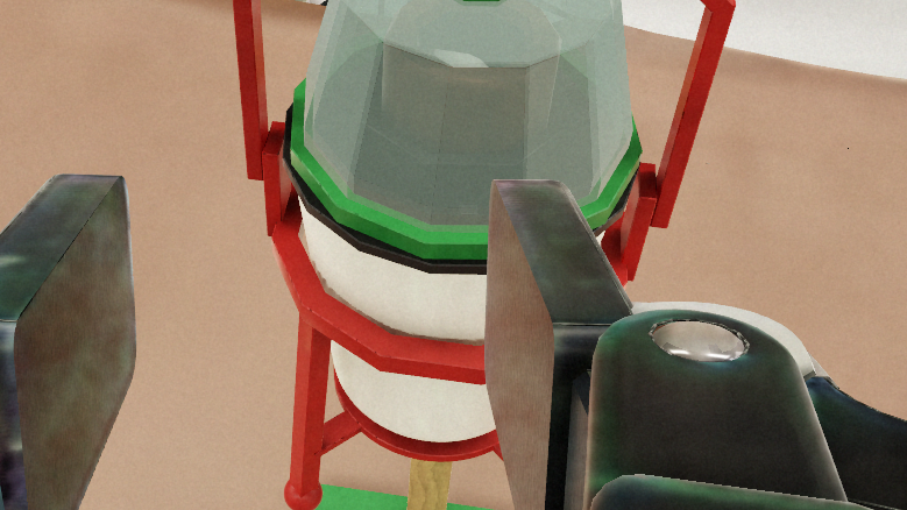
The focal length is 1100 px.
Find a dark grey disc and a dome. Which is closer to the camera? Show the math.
Dark grey disc: pixel (387, 252), depth ≈ 22.4 cm
Dome: pixel (452, 83), depth ≈ 20.2 cm
Depths: 20.2 < 22.4
Answer: dome
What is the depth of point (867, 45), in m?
0.943
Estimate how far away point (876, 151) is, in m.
0.833
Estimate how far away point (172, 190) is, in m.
0.802
